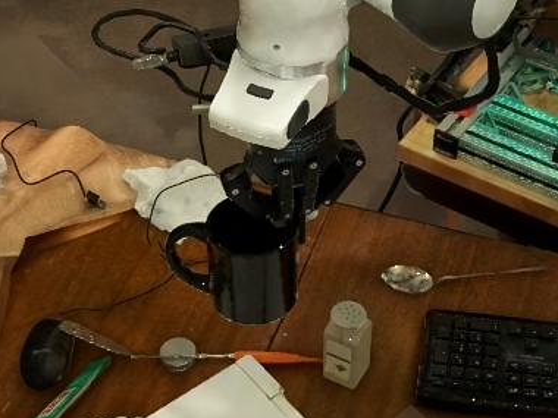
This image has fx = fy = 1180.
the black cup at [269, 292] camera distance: 1.06 metres
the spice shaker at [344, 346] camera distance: 1.29 metres
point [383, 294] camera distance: 1.44 metres
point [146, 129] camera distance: 2.85 metres
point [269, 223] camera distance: 1.10 metres
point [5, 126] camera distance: 1.67 metres
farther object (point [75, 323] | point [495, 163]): Point [495, 163]
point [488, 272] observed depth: 1.47 metres
